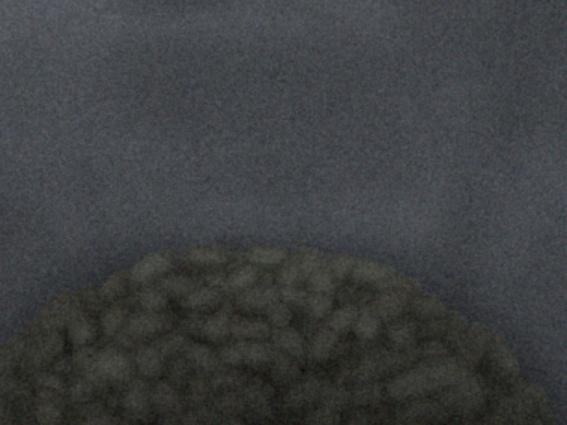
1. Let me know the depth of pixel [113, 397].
~5 inches
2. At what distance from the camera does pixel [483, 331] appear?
~5 inches
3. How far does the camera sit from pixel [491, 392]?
~5 inches
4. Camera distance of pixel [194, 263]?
~5 inches
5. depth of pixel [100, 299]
~5 inches
